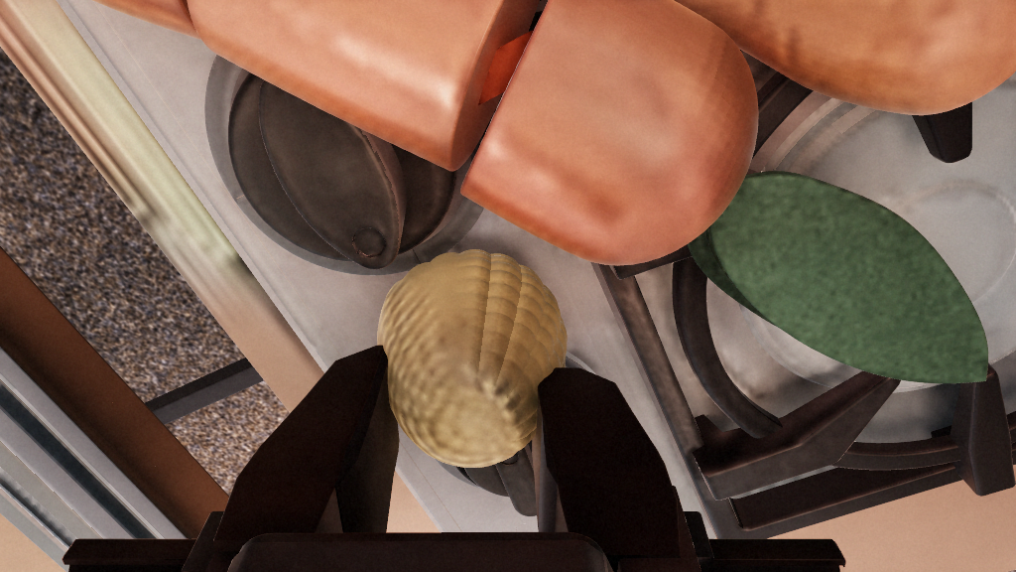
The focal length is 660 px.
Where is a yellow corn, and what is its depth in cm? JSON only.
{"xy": [489, 357], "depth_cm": 10.3}
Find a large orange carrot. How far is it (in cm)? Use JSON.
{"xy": [662, 167], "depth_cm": 8.1}
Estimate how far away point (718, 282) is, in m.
0.109
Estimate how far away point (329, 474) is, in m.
0.083
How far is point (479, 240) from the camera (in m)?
0.145
